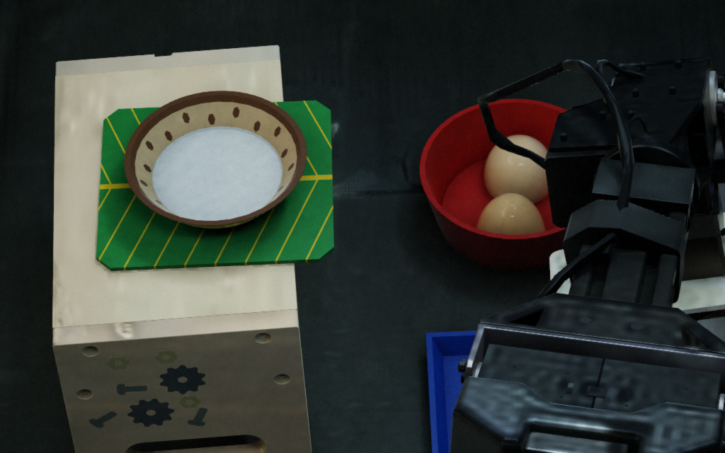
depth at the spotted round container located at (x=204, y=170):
1.43m
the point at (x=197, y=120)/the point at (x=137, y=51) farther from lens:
the point at (x=137, y=51)
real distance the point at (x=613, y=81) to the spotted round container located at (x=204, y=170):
0.27m
